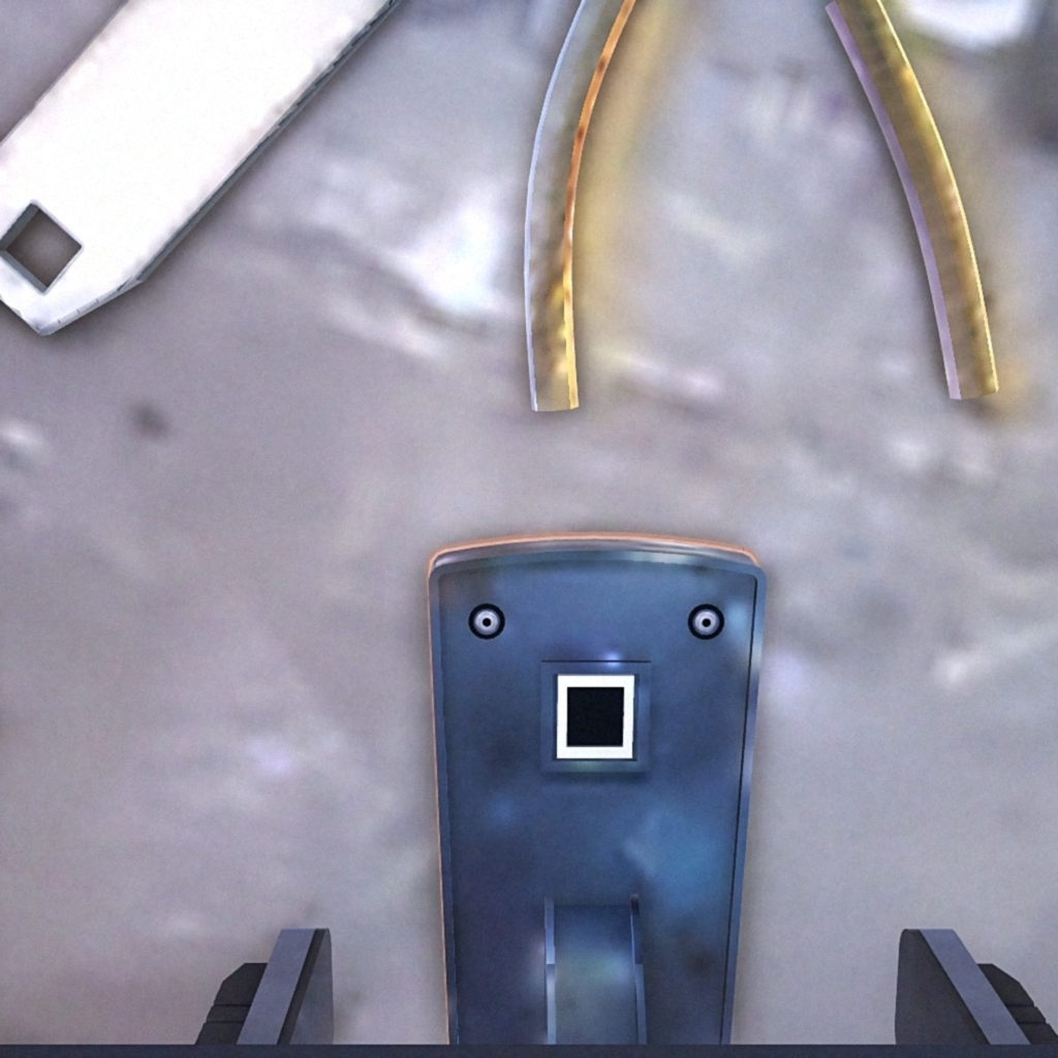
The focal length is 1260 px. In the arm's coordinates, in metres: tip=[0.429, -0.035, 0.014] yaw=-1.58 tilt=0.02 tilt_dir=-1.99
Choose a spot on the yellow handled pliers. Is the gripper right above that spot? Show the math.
Yellow handled pliers: at (946, 213)
Going straight down, the gripper lands at: (598, 872)
Error right in the picture ≈ 0.057 m
Error up in the picture ≈ 0.116 m
Picture right, in the arm's axes = (cos(yaw), sin(yaw)) = (cos(-1.58), sin(-1.58)) = (-0.009, -1.000)
Picture up, in the arm's axes = (-sin(yaw), cos(yaw)) = (1.000, -0.009)
Move = error right · picture right + error up · picture up = 0.057 · (-0.009, -1.000) + 0.116 · (1.000, -0.009) = (0.115, -0.058) m
Goal = tip + move = (0.429, -0.035) + (0.115, -0.058) = (0.544, -0.093) m
Length of the move = √(0.115² + (-0.058)²) = 0.129 m
Lined up (within 0.02 m)? 0.129 ≥ 0.02, so no
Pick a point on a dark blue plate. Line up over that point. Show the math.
Dark blue plate: at (549, 698)
Going straight down, the gripper lands at: (598, 872)
Error right in the picture ≈ -0.008 m
Error up in the picture ≈ 0.034 m
Picture right, in the arm's axes = (cos(yaw), sin(yaw)) = (cos(-1.58), sin(-1.58)) = (-0.009, -1.000)
Picture up, in the arm's axes = (-sin(yaw), cos(yaw)) = (1.000, -0.009)
Move = error right · picture right + error up · picture up = -0.008 · (-0.009, -1.000) + 0.034 · (1.000, -0.009) = (0.034, 0.008) m
Goal = tip + move = (0.429, -0.035) + (0.034, 0.008) = (0.463, -0.027) m
Length of the move = √(0.034² + 0.008²) = 0.035 m
Lined up to begin with (within 0.02 m)? 0.035 ≥ 0.02, so no
